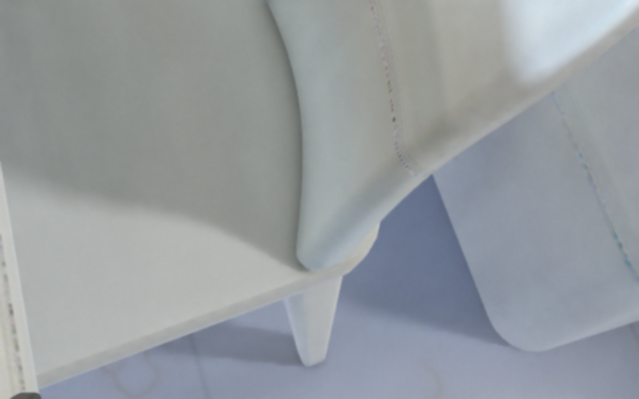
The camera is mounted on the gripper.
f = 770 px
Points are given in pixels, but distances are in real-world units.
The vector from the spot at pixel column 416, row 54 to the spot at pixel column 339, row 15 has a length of 10.7cm.
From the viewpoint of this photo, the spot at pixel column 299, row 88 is 54.0cm away.
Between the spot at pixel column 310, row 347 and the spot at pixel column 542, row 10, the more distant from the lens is the spot at pixel column 310, row 347.
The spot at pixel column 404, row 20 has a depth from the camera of 41.2cm.
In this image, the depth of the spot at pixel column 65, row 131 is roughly 50.0cm.
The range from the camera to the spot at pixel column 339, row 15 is 48.4cm.
